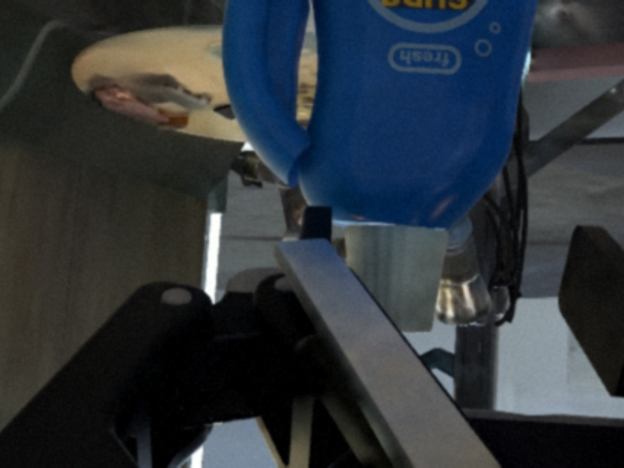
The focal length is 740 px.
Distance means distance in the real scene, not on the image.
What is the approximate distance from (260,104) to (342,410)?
95 mm

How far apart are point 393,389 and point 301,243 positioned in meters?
0.041

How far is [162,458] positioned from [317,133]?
0.268 ft

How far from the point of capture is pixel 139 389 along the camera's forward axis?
100mm

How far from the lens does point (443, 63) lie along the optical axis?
0.164 metres

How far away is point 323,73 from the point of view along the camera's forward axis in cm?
17.2

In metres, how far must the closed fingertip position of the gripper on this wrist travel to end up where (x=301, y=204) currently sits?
1.389

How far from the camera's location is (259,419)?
0.128 m

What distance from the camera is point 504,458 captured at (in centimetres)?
9.1

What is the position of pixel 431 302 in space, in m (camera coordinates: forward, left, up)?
(0.172, -0.028, -0.016)

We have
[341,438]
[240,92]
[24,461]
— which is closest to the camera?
[24,461]

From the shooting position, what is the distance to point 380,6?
0.166 metres

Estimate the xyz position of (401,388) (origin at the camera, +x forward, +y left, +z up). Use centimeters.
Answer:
(8.7, -1.1, -1.8)

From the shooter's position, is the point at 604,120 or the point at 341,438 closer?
the point at 341,438

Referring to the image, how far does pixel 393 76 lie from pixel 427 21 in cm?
1.5

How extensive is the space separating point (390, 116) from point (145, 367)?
0.282 ft

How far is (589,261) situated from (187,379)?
89 mm

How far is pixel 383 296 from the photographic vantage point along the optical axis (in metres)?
0.168

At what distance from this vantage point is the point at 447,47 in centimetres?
16.4

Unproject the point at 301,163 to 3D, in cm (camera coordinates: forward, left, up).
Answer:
(17.3, 0.2, 1.7)

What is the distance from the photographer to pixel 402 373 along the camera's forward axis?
3.55 inches

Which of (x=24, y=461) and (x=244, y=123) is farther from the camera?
(x=244, y=123)

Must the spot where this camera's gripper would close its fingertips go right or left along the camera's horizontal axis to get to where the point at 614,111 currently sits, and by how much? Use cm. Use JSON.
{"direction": "right", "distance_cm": 73.0}

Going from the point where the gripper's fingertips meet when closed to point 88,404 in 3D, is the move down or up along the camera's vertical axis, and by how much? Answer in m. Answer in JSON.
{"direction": "down", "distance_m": 0.018}

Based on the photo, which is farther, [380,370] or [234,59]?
[234,59]

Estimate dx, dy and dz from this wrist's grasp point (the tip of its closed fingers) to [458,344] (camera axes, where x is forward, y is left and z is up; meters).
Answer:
(1.491, -0.298, -0.245)

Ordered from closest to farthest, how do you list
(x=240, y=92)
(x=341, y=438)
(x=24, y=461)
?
(x=24, y=461), (x=341, y=438), (x=240, y=92)
